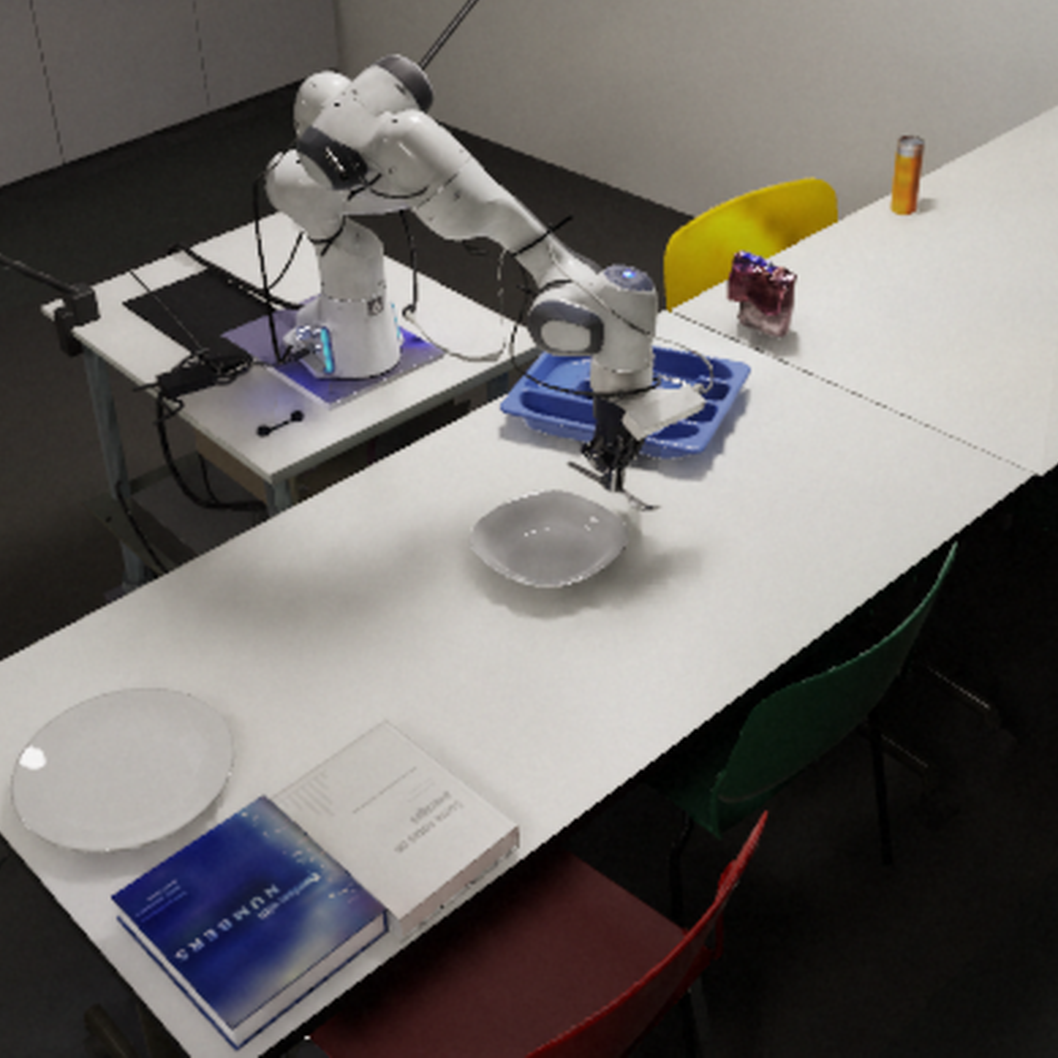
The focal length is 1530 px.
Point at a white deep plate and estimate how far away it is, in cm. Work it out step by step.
Pixel: (539, 539)
Edge pixels: (471, 538), (628, 538)
Size in pixels = 628 − 471 = 157 px
True size ≈ 22.6 cm
Distance from the camera = focal length × true size ÷ size in pixels = 1530 × 22.6 ÷ 157 = 220.2 cm
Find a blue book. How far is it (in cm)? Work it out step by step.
Pixel: (289, 909)
Edge pixels: (169, 978), (326, 852)
Size in pixels = √((326 − 169)² + (978 − 852)²) = 201 px
True size ≈ 21.4 cm
Distance from the camera = focal length × true size ÷ size in pixels = 1530 × 21.4 ÷ 201 = 162.9 cm
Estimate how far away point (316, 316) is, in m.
2.610
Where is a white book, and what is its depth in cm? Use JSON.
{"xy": [420, 863], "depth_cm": 171.7}
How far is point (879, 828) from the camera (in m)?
2.602
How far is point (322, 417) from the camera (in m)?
2.542
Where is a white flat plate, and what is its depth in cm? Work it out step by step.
Pixel: (150, 787)
Edge pixels: (11, 798), (233, 742)
Size in pixels = √((233 − 11)² + (798 − 742)²) = 229 px
True size ≈ 27.4 cm
Distance from the camera = focal length × true size ÷ size in pixels = 1530 × 27.4 ÷ 229 = 183.1 cm
